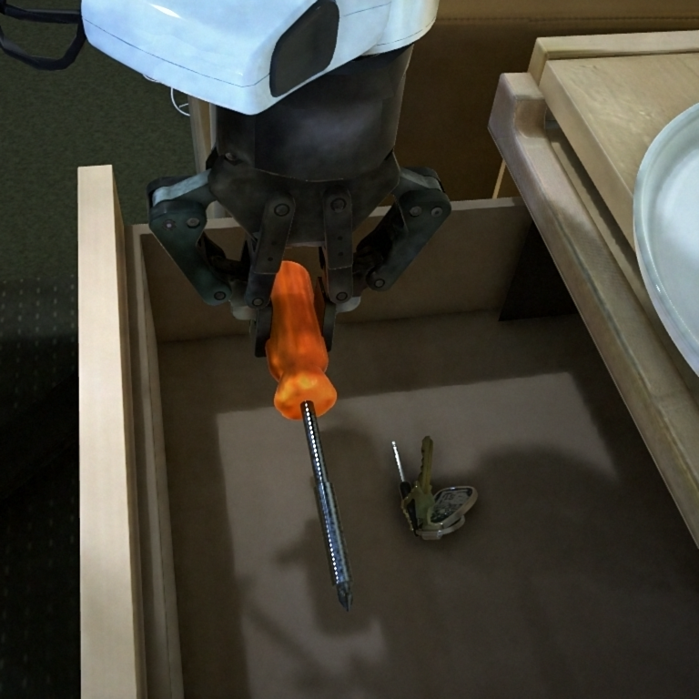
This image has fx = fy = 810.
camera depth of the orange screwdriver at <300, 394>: 38.2 centimeters
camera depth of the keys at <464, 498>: 44.1 centimeters
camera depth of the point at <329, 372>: 50.8 centimeters
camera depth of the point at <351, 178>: 34.3 centimeters
